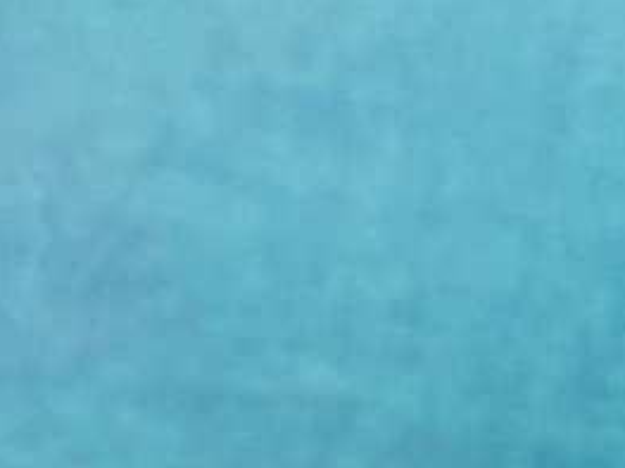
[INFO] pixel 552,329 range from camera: 41 centimetres
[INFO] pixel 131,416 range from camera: 43 centimetres
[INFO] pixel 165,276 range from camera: 42 centimetres
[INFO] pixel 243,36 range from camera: 41 centimetres
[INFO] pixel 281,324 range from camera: 42 centimetres
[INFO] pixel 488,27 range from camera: 40 centimetres
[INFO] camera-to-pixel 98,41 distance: 41 centimetres
